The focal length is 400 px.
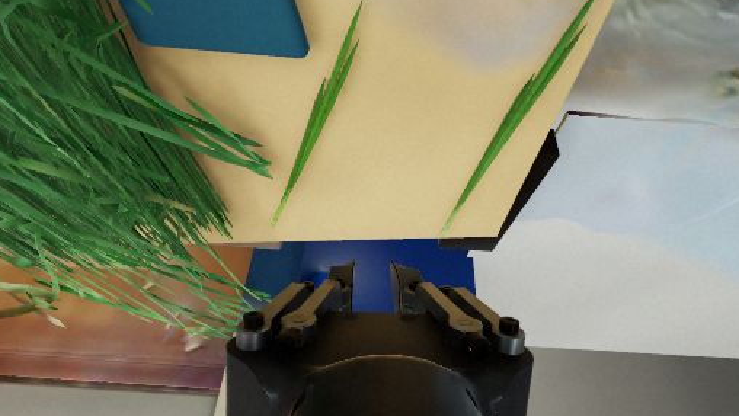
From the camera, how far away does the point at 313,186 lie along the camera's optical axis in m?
0.319

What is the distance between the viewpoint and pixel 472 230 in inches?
14.32

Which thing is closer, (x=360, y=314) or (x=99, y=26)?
(x=360, y=314)

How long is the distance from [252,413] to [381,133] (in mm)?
186

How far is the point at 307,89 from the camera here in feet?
0.758

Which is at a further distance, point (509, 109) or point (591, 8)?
point (509, 109)

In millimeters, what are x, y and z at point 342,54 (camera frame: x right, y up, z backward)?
(-13, 79, -205)

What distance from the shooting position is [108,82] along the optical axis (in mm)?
203

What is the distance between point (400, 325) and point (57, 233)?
0.251 meters

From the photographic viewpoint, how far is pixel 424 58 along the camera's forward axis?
0.207 metres

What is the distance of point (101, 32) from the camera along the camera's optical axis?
0.180 m

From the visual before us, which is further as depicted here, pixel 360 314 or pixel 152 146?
pixel 152 146

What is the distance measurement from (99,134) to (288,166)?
11.7 centimetres

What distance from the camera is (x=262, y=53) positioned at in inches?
7.76

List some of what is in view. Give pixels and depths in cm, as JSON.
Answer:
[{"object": "green chive stalk", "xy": [553, 60], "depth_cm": 19.7}]

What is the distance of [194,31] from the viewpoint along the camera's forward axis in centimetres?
18.9

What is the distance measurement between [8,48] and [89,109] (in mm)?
36

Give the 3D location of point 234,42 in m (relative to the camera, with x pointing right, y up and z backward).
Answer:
(-0.064, 0.079, -0.193)
